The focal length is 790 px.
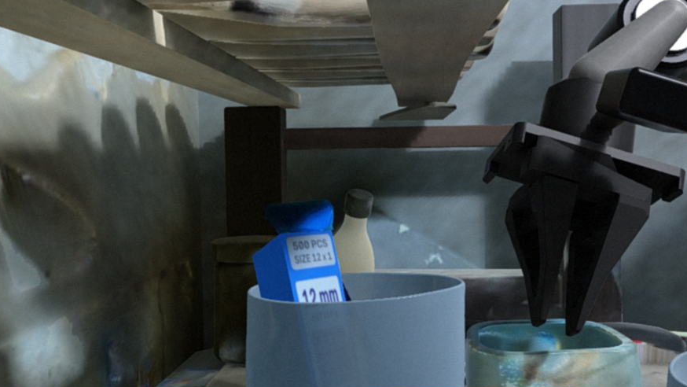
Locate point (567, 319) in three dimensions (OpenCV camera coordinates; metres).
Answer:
(0.127, 0.071, 0.448)

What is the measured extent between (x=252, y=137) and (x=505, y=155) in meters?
0.417

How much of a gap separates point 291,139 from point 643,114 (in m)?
0.527

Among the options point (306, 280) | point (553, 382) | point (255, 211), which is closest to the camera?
point (553, 382)

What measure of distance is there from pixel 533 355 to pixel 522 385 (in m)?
0.019

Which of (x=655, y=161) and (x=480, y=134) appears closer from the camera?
(x=655, y=161)

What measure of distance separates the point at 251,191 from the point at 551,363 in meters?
0.452

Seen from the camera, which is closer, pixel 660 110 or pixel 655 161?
pixel 660 110

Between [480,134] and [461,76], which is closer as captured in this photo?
[461,76]

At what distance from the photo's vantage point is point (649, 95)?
1.221 feet

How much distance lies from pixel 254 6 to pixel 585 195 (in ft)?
0.688

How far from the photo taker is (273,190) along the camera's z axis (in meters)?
0.841

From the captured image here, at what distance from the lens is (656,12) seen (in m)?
0.472

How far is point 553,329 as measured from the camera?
554 mm

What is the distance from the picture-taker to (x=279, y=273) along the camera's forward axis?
50.1 cm

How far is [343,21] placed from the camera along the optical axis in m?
0.428

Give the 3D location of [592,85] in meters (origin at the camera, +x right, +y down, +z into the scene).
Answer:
(0.146, -0.063, 0.464)

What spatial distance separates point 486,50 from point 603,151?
166 mm

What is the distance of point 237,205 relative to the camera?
0.845 metres

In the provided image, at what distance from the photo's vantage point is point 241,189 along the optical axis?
33.24 inches

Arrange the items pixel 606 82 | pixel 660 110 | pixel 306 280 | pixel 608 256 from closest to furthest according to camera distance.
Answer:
pixel 660 110
pixel 606 82
pixel 608 256
pixel 306 280

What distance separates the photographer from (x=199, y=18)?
0.446m

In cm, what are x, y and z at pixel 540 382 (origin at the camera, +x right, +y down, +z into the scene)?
(11.5, 11.1, 46.4)
